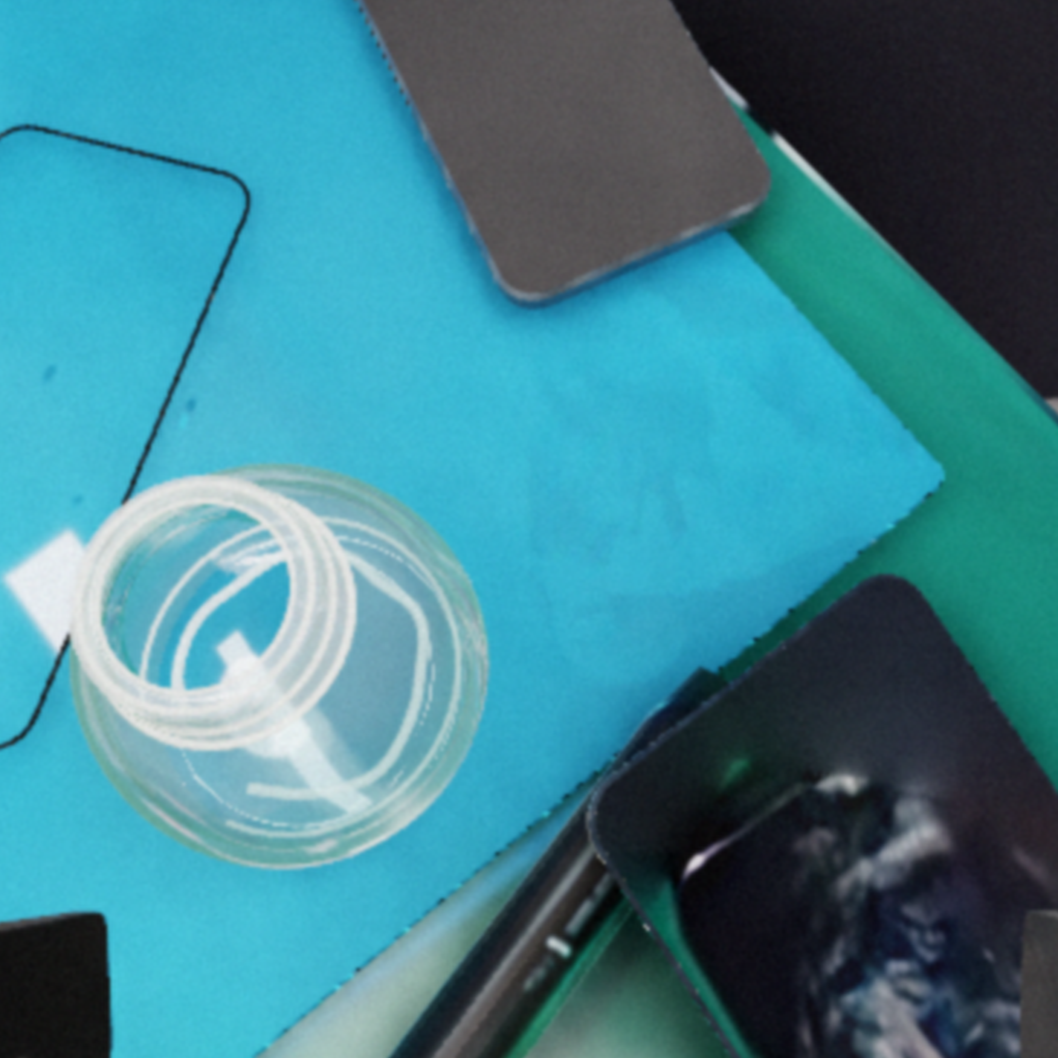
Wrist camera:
Of the pair the dark grey phone at (543, 155) and the clear jar at (218, 688), the one farther out is the dark grey phone.
The width across the clear jar at (218, 688) works out to 7.7 cm.
